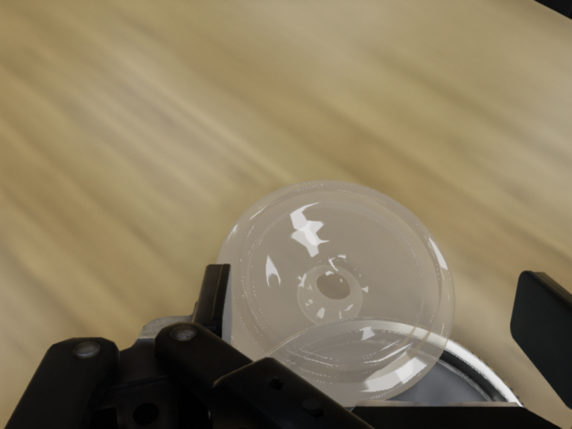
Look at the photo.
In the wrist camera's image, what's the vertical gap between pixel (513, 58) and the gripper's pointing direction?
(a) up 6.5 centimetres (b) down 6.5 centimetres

(a)

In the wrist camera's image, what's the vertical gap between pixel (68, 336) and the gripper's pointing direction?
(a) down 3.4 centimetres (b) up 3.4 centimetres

(a)

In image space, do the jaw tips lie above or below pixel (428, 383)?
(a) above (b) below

(a)

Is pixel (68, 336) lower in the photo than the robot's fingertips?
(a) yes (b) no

(a)

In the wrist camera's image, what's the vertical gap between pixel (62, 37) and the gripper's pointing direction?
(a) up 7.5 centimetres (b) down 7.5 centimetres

(a)

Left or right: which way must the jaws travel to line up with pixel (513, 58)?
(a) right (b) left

(a)

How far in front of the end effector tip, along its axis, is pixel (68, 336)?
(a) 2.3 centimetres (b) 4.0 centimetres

(a)

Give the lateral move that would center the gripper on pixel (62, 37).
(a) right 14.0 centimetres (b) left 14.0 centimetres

(b)

